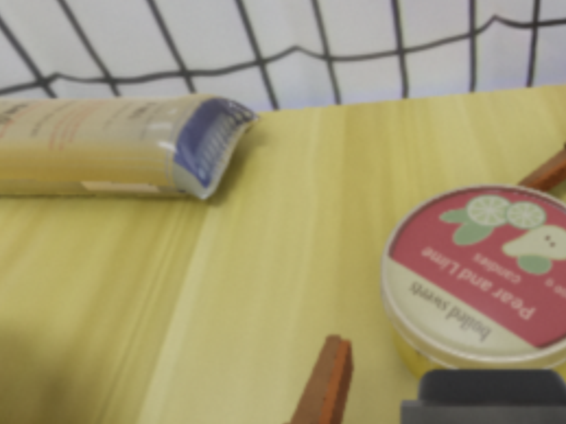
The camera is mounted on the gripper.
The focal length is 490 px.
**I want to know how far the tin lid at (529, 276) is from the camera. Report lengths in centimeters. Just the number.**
17.6

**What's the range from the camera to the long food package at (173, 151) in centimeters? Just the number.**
31.0

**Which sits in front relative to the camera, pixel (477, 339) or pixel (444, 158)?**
pixel (477, 339)

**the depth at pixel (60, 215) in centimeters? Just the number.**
35.6

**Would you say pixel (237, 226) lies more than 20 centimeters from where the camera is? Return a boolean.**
true

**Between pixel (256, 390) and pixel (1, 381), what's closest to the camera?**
pixel (256, 390)

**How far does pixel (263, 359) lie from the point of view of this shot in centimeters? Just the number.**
23.4

